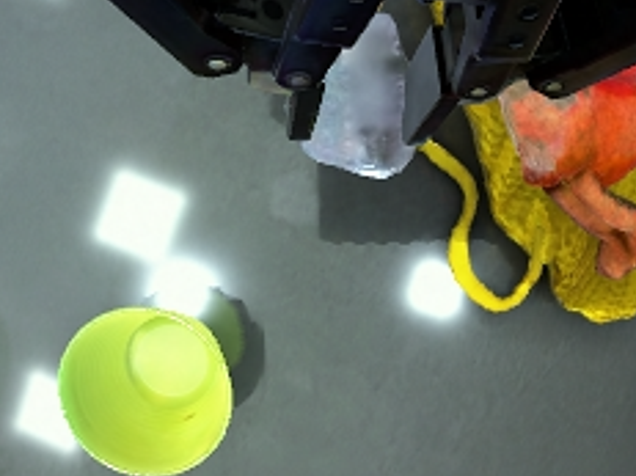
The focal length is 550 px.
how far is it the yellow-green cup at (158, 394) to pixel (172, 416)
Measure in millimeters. 23
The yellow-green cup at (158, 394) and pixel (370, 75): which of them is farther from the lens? yellow-green cup at (158, 394)
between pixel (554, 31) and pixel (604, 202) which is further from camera pixel (604, 202)
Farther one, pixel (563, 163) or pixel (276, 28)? pixel (563, 163)
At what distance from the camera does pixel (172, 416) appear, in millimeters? 285
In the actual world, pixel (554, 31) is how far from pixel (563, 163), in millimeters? 139
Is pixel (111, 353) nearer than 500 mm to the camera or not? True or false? true
